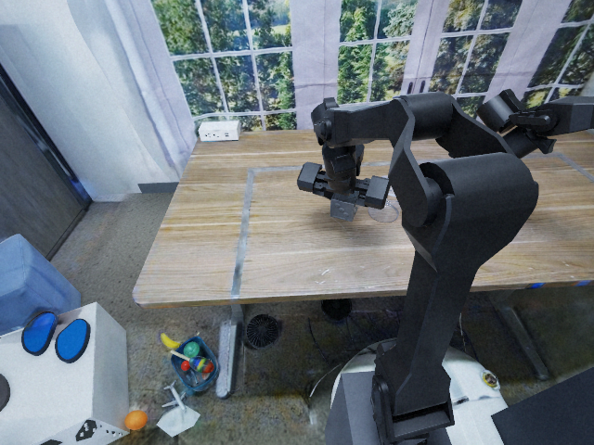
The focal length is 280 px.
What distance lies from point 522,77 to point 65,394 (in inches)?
77.80

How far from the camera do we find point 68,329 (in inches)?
42.60

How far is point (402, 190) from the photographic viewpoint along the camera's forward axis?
0.216 m

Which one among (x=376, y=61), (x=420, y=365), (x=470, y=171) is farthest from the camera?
(x=376, y=61)

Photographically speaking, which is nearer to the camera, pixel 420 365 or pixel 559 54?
pixel 420 365

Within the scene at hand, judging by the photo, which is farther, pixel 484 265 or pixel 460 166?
pixel 484 265

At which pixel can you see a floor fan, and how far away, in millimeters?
[262, 337], 1322 millimeters

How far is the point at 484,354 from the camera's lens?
50.93 inches

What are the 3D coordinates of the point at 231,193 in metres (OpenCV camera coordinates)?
(-0.192, -0.086, 0.810)

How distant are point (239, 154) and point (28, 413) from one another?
1.102 m

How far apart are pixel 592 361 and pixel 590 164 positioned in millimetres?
762

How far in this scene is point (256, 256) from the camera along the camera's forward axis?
64.1 cm

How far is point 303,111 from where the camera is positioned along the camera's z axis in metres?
1.045

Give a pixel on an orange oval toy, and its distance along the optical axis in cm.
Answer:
(138, 418), 107.3 cm

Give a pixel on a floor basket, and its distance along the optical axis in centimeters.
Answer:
(192, 351), 122.9 centimeters

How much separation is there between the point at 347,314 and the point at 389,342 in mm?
1094

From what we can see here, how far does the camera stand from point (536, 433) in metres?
0.671

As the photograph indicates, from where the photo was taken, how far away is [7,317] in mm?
1143

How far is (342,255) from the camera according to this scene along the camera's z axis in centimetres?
63.9

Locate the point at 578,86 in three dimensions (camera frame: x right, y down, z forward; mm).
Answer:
(1086, -524, 1067)
